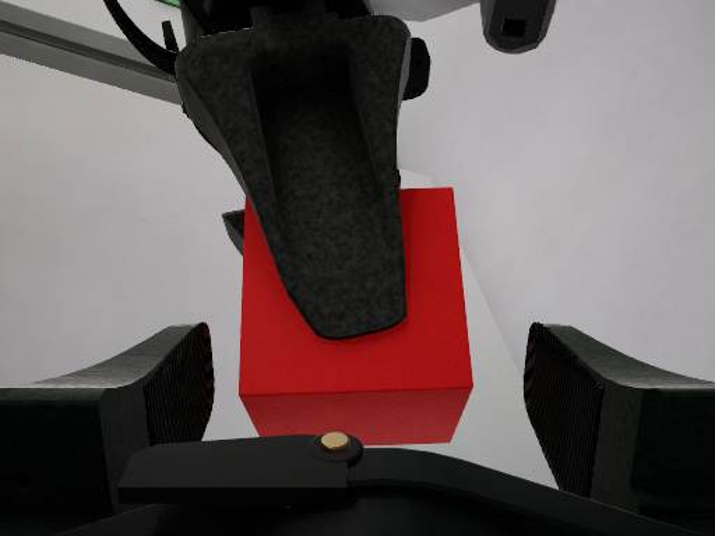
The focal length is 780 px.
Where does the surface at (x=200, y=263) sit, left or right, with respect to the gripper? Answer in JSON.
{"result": "left"}

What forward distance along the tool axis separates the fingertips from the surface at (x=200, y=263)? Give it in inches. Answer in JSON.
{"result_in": 15.0}

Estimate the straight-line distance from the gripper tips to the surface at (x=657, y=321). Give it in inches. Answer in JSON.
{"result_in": 16.6}

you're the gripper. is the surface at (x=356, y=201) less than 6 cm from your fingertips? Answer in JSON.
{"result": true}

